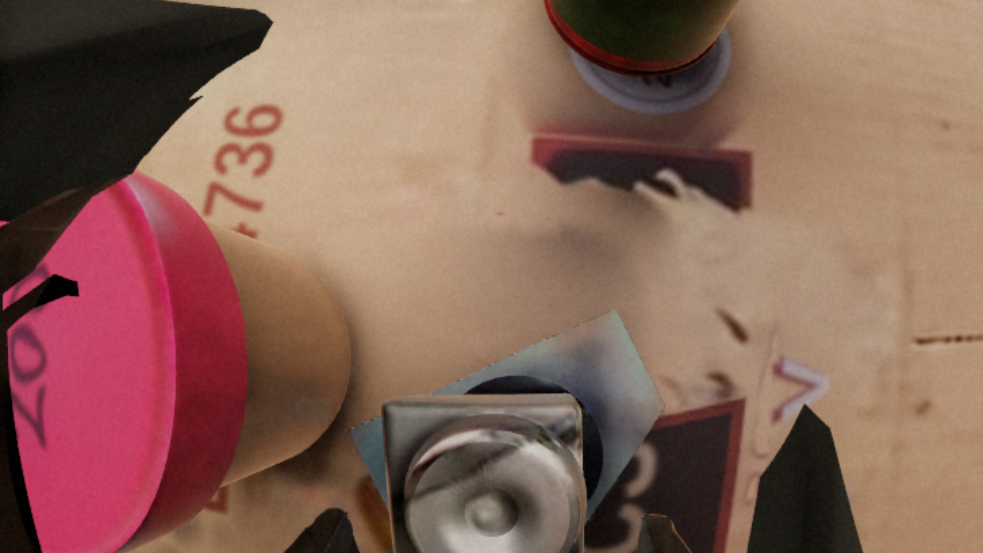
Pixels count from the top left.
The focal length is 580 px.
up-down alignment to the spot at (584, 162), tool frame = up by 4.1 centimeters
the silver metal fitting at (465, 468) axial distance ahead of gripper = 0.7 centimeters
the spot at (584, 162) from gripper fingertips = 11.3 centimeters
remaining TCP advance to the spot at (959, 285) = 7.6 centimeters
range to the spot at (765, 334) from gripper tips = 10.6 centimeters
